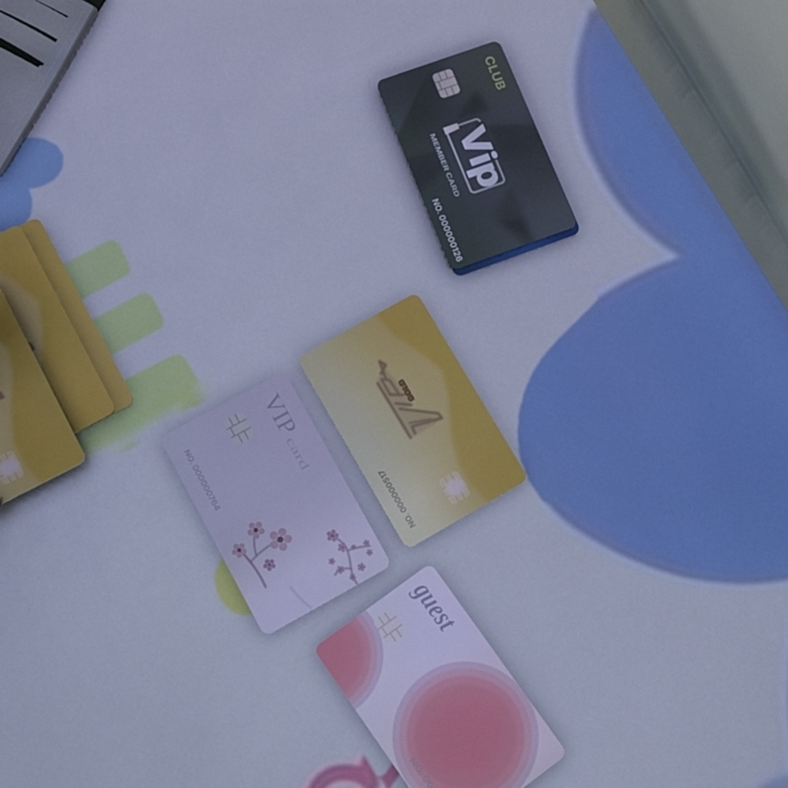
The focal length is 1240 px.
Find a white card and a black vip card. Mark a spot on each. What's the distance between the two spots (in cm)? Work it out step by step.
White card: pixel (463, 711), depth ≈ 45.8 cm
Black vip card: pixel (463, 172), depth ≈ 49.8 cm
Difference across the image ≈ 20.6 cm
Depth difference = 49.8 − 45.8 = 4.0 cm
Total distance = √(difference across the image² + depth difference²) = √(20.6² + 4.0²) = 21.0 cm
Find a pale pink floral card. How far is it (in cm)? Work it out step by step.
Position in the image: (294, 501)
Edges: (222, 404), (328, 600)
Span in the image = √((328 − 222)² + (600 − 404)²) = 223 px
True span ≈ 8.6 cm
Depth = focal length × true span / span in the image = 1240 × 8.6 / 223 = 47.8 cm
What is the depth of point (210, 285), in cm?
49.1
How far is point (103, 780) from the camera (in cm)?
45.2
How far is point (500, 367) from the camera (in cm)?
48.7
